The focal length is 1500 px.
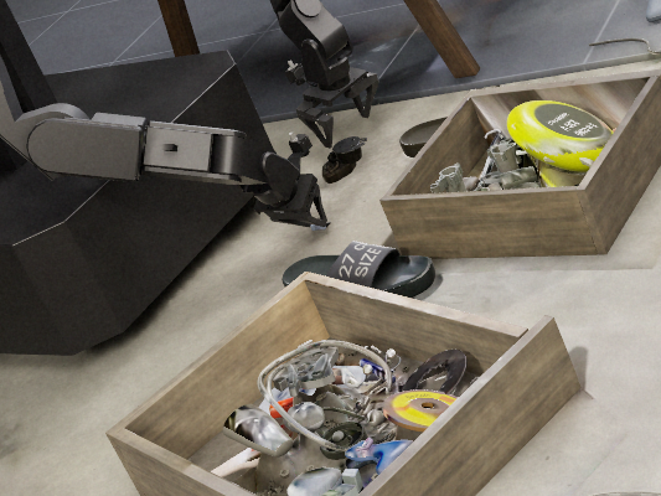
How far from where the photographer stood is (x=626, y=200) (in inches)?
84.18

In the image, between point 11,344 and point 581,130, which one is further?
point 11,344

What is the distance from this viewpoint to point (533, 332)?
1.778 m

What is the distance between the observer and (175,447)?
200.3 cm

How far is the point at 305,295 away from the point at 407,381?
0.252 meters

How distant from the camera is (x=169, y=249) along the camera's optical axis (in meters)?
2.419

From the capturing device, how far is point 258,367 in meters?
2.076

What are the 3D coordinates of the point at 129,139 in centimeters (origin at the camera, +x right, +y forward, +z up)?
(-29.6, 221.4, 16.0)

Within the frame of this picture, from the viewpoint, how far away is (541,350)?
1.783 meters

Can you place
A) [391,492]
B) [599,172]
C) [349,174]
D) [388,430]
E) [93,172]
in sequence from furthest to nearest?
[349,174] > [93,172] > [599,172] > [388,430] > [391,492]

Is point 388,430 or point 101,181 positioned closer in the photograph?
point 388,430

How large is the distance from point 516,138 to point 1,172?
0.883 metres

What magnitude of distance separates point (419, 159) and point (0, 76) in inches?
25.28

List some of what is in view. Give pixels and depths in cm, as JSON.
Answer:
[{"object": "wooden furniture", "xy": [444, 30], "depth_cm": 272.4}, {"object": "wooden tool box", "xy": [576, 230], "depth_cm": 208.2}]

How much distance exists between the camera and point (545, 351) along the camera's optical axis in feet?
5.864

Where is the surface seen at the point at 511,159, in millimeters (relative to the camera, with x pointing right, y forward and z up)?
(276, 2285, 135)

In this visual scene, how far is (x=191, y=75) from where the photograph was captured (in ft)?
8.509

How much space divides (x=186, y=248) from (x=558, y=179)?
62.7 centimetres
